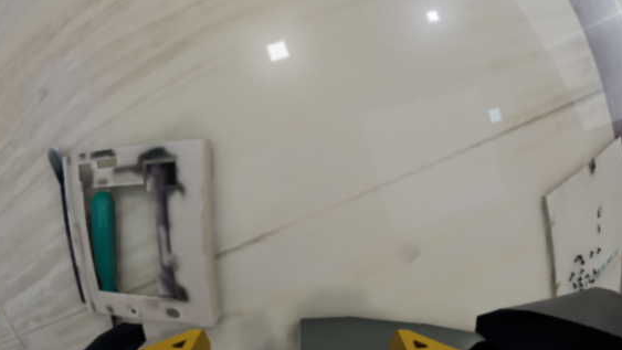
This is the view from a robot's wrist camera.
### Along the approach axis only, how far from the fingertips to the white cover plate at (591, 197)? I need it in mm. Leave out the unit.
116

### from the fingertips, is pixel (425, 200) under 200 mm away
Yes.

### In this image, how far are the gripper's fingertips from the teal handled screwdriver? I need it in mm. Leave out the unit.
182

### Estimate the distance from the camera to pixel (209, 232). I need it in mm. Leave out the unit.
200

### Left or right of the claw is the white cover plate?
right

